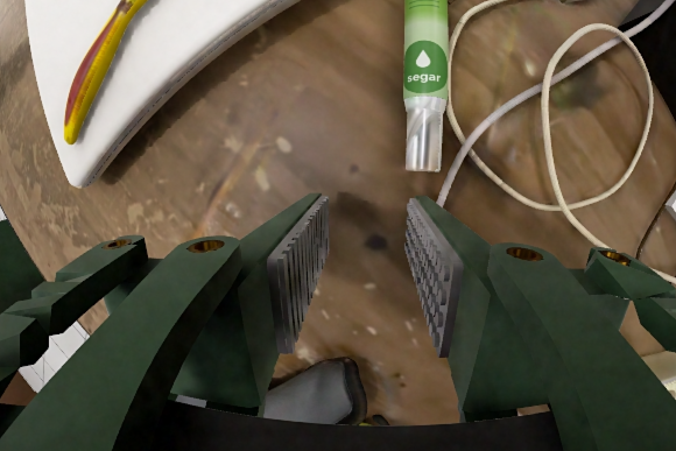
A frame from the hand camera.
Q: teleop check: sideways distance from claw to the green tube at pixel <434, 70>? Round it.
A: 3 cm to the right
Q: Left or right: which way must the jaws travel to line up with the spot at pixel <618, 246>?
A: right
Q: How do I get my jaws over to the pale lilac cord at pixel <512, 105>? Need all three directions. Round it.
A: 6 cm to the right, 5 cm up, 2 cm forward
Q: How far does the hand have to reach forward to get level with the spot at pixel <469, 89>? Round it.
A: around 3 cm
